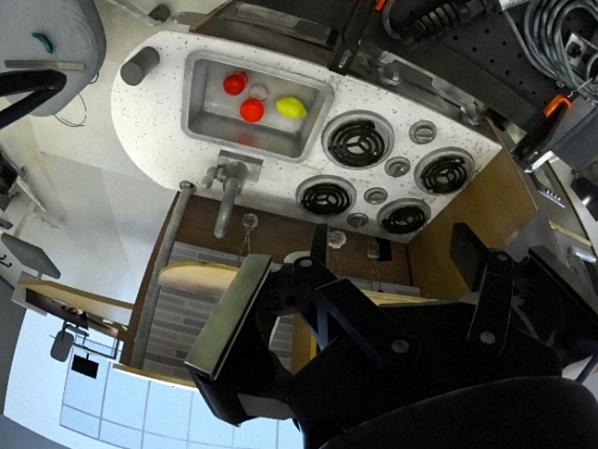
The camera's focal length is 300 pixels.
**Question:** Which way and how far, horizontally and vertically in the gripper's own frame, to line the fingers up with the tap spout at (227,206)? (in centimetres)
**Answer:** left: 19.1 centimetres; down: 8.4 centimetres

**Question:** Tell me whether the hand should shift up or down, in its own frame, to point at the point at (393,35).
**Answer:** up

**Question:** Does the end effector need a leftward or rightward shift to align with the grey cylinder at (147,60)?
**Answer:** left

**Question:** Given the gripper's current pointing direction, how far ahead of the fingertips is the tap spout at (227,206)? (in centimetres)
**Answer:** roughly 23.0 centimetres

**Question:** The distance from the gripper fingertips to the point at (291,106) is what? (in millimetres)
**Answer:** roughly 409 millimetres

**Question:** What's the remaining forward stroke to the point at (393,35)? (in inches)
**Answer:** roughly 5.1 inches

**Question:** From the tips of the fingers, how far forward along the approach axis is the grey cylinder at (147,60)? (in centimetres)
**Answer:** roughly 26.0 centimetres

